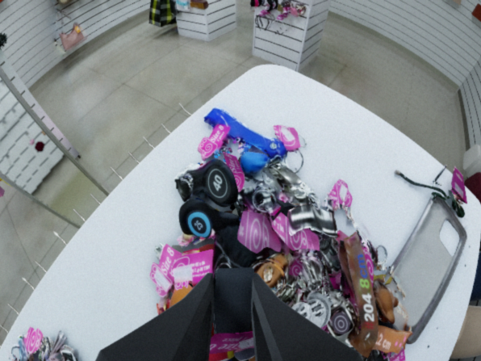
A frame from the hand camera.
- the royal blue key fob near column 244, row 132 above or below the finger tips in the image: above
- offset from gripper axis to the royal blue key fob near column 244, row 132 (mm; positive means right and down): [12, -60]
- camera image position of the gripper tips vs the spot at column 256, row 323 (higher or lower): higher
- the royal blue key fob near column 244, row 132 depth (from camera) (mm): 260
